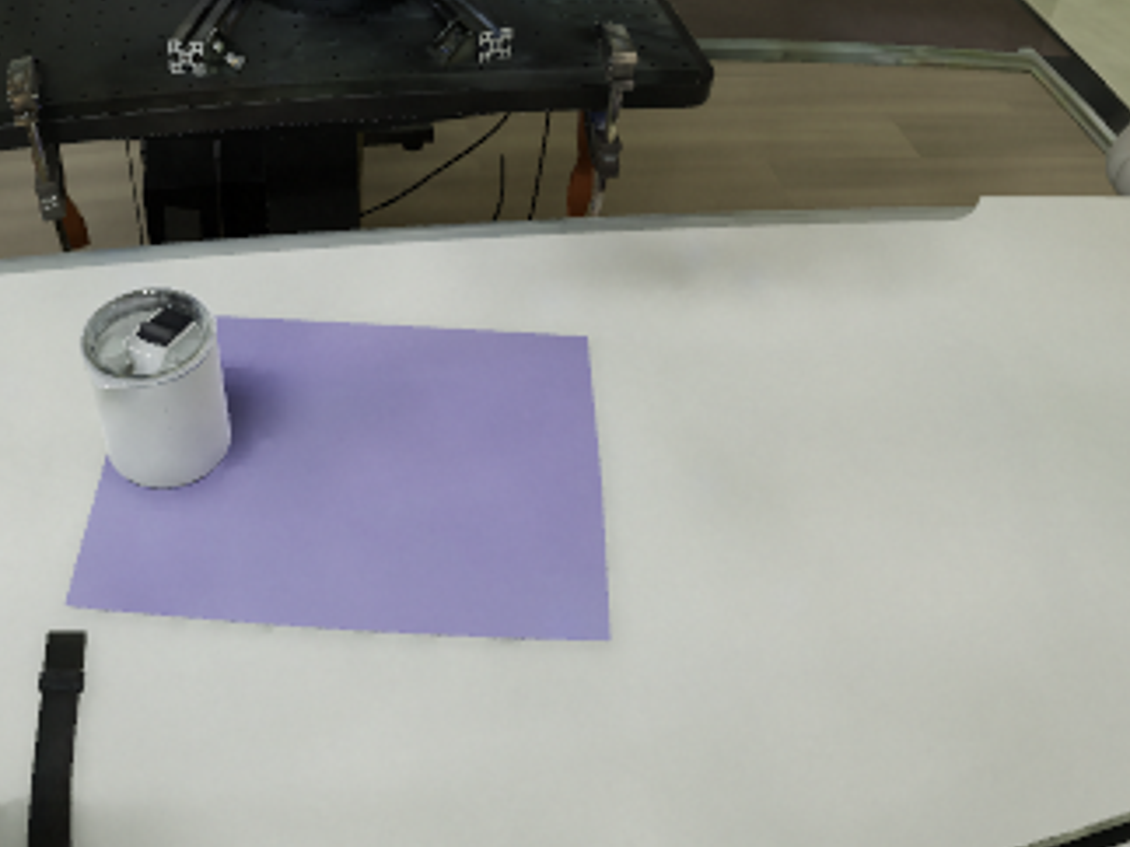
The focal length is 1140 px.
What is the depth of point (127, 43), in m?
0.927
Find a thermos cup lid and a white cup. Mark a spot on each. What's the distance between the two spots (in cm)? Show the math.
Thermos cup lid: at (117, 355), depth ≈ 66.6 cm
White cup: at (176, 425), depth ≈ 67.8 cm
Difference in the image plane ≈ 5.5 cm
Depth difference = 67.8 - 66.6 = 1.2 cm
Distance = √(difference in the image plane² + depth difference²) = √(5.5² + 1.2²) = 5.6 cm
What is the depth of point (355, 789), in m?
0.589
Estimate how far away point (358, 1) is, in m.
0.993
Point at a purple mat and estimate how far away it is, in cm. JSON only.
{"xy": [383, 505], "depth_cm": 72.1}
